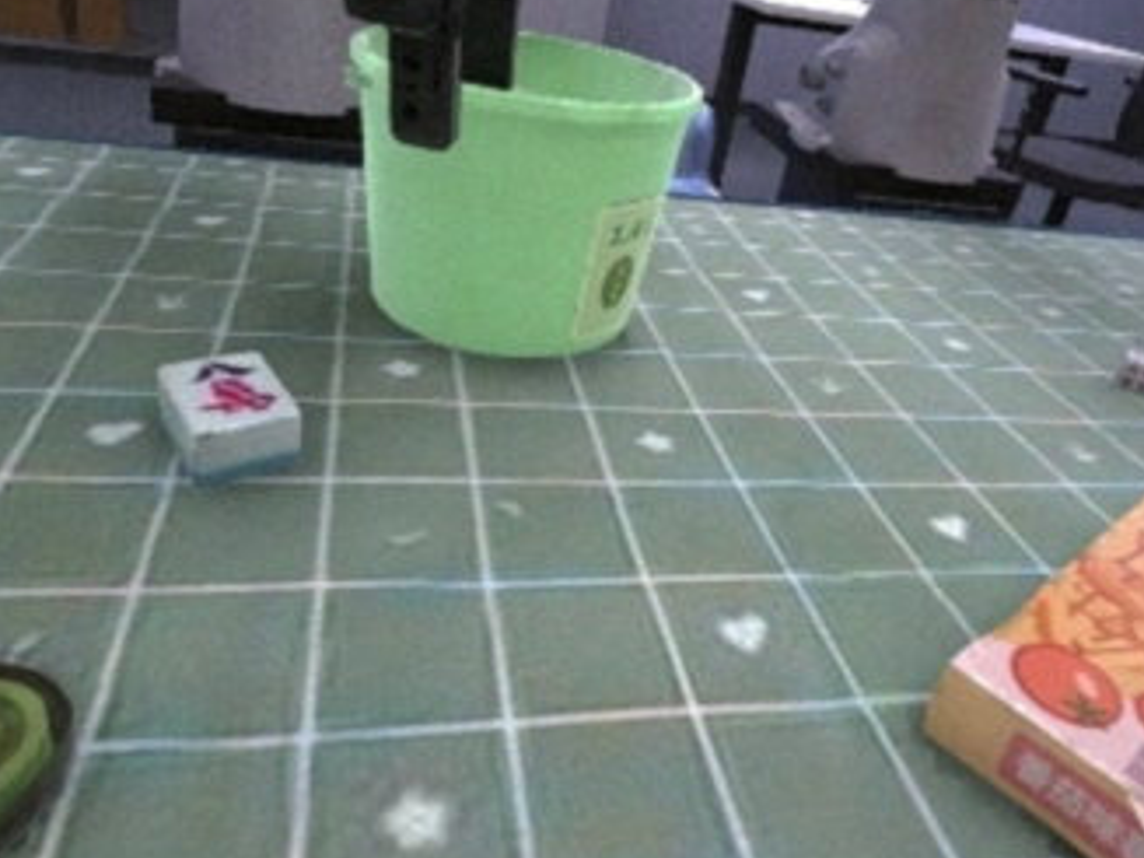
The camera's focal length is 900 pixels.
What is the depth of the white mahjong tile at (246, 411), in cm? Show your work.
Real size ≈ 4.2 cm
Opposite edges: (167, 430), (293, 400)
Size in the image = √((293 − 167)² + (430 − 400)²) = 130 px
Depth = focal length × real size / size in the image = 900 × 4.2 / 130 = 29.1 cm
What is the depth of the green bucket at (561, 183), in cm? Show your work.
Real size ≈ 12.3 cm
Opposite edges: (364, 169), (657, 218)
Size in the image = √((657 − 364)² + (218 − 169)²) = 297 px
Depth = focal length × real size / size in the image = 900 × 12.3 / 297 = 37.3 cm
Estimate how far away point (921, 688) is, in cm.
25.0
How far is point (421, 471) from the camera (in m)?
0.302
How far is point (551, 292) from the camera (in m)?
0.366
